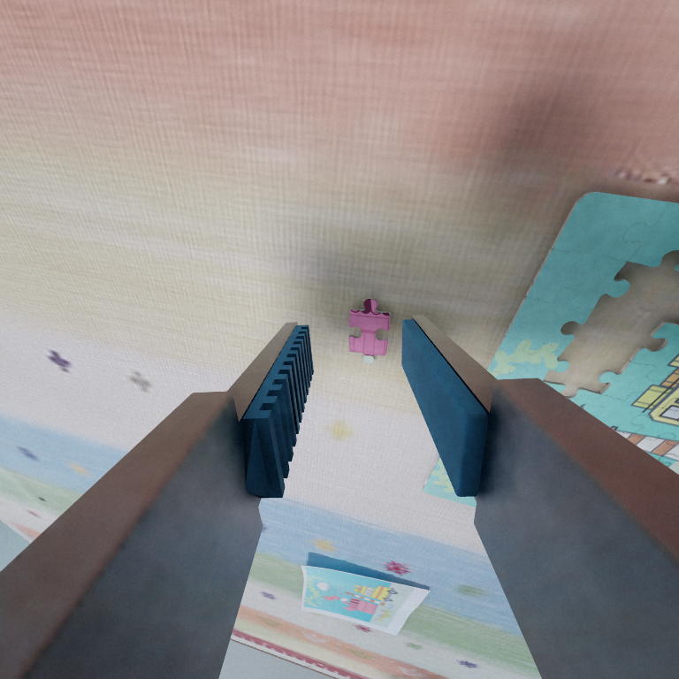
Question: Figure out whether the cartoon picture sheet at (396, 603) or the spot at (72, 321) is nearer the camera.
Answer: spot at (72, 321)

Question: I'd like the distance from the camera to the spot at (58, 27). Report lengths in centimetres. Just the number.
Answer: 8.0

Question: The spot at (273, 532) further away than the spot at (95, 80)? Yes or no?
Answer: yes

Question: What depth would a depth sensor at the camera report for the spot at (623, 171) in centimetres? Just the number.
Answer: 6.9

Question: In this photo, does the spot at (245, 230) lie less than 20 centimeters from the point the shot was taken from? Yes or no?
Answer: yes

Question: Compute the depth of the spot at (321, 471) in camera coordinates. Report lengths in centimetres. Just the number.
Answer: 17.1

